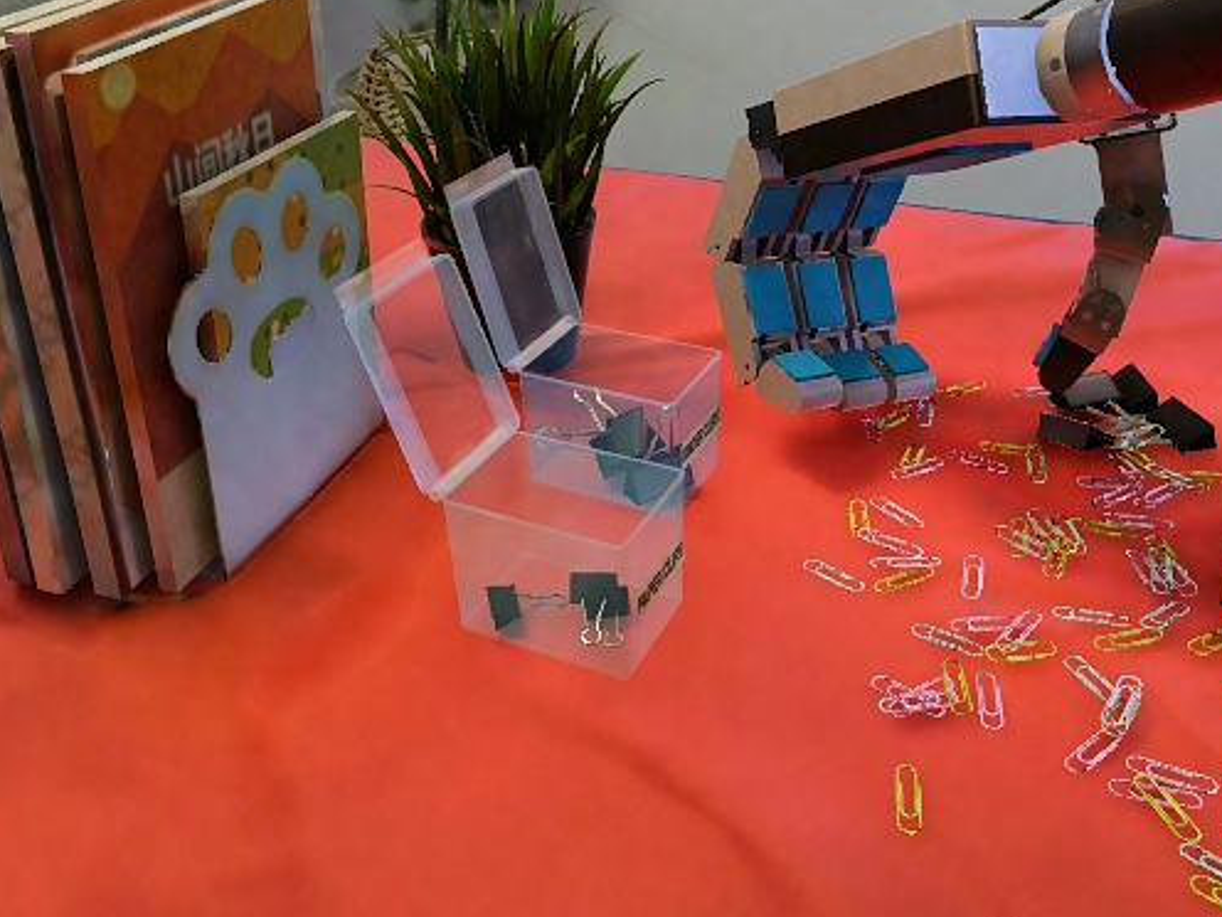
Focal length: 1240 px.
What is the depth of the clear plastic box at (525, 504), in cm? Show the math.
Physical span: about 15.1 cm
Edge pixels: (357, 349), (662, 631)
Span in the image = sqrt((662 - 357)^2 + (631 - 349)^2) = 415 px
Distance = focal length * physical span / span in the image = 1240 * 15.1 / 415 = 45.1 cm
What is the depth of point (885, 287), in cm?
60.2
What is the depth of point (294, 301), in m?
0.52
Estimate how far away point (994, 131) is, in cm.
44.5
